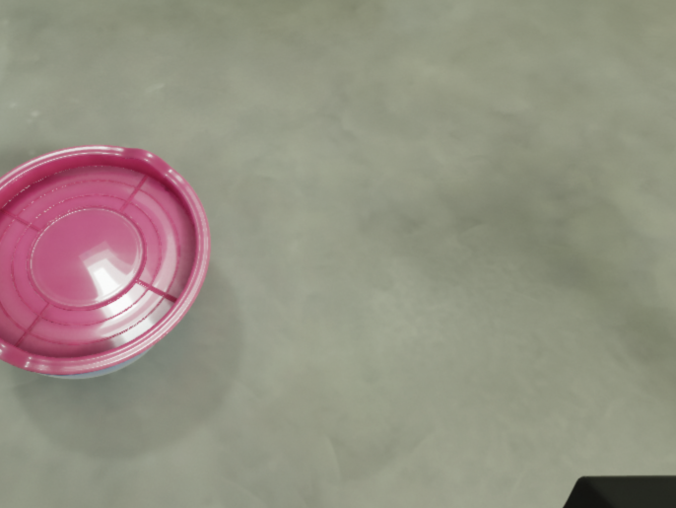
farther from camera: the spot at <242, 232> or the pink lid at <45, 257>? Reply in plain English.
The spot at <242, 232>.
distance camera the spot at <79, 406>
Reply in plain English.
Its depth is about 13.2 inches.
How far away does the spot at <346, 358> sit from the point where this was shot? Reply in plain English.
Around 15.7 inches.
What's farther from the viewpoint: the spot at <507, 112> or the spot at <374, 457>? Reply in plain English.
I'd go with the spot at <507, 112>.
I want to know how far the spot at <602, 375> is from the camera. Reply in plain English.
That's 17.4 inches.
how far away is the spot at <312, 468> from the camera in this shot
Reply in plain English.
14.0 inches or so.
